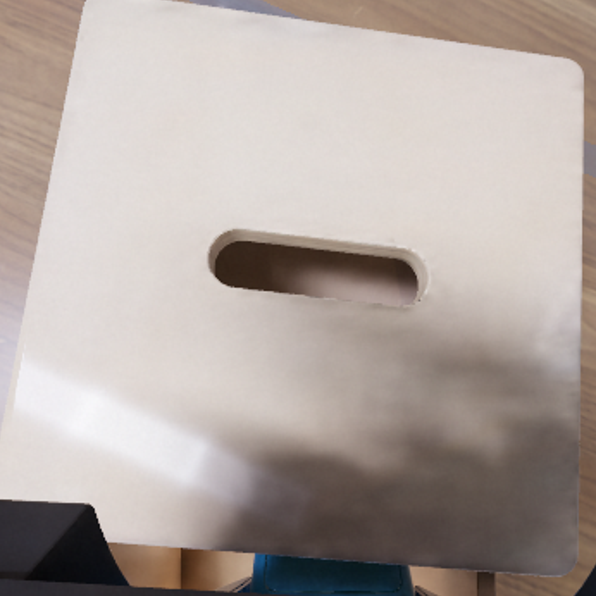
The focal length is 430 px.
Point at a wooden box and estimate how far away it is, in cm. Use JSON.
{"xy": [211, 324], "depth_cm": 11.2}
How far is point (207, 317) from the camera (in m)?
0.113
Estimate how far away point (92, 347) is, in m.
0.110
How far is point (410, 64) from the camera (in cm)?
12.6
